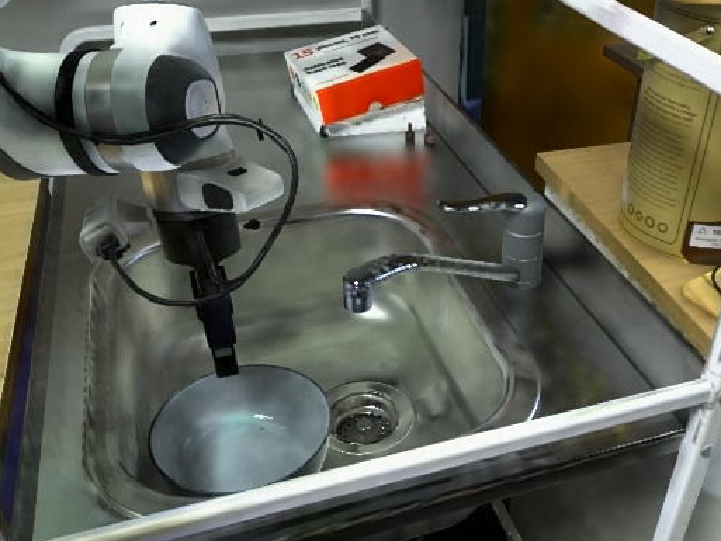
Where along the depth axis is the sink strainer at (359,413), counting from the camera?
35.6 in

How far would I have to move to get from the tap at (524,232) to point (363,200) in a straight line?
10.7 in

depth check: point (255,152) vs point (471,398), which is farther
point (255,152)

So how far away from us is the tap at (524,232) in this picture?
29.8 in

Depth to point (106,212), please.
28.2 in

